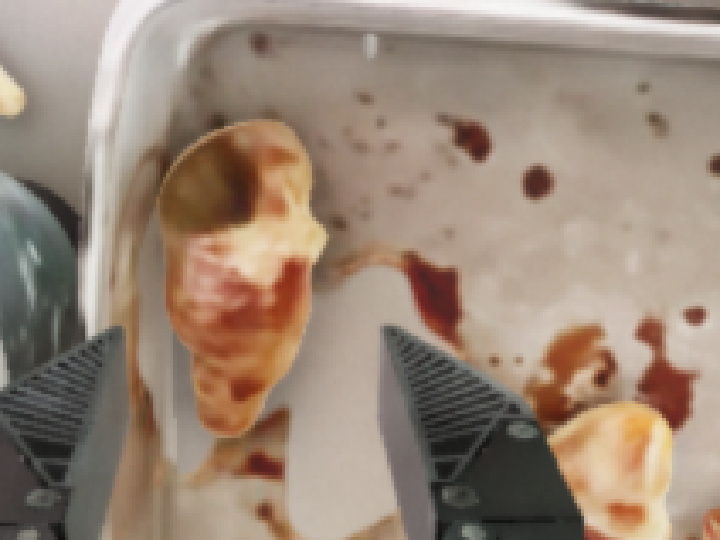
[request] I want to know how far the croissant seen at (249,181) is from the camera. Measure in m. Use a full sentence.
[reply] The estimated depth of the croissant seen at (249,181) from the camera is 0.242 m.
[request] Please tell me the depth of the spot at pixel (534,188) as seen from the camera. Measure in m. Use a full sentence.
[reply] In this image, the depth of the spot at pixel (534,188) is roughly 0.269 m.
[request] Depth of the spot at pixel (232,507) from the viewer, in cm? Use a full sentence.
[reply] The spot at pixel (232,507) lies at roughly 30.0 cm from the camera.
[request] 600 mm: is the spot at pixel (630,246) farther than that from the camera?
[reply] No
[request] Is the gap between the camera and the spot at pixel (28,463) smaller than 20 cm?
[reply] Yes
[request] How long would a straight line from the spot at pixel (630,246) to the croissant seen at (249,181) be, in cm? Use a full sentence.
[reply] The vector from the spot at pixel (630,246) to the croissant seen at (249,181) has a length of 11.4 cm.
